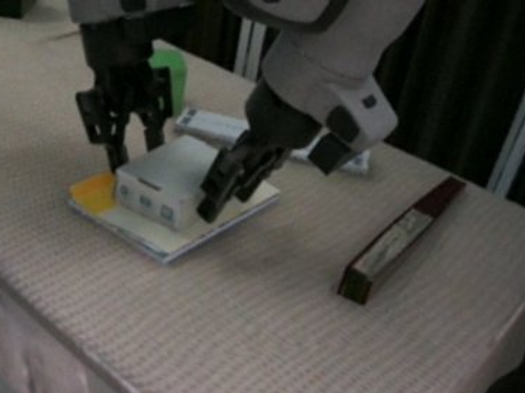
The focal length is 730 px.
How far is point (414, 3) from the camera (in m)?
0.572
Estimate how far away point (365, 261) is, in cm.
72.6
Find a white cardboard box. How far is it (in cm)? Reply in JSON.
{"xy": [166, 174], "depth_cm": 78.4}
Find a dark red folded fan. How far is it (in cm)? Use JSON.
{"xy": [367, 269], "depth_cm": 71.5}
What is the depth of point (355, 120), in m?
0.620
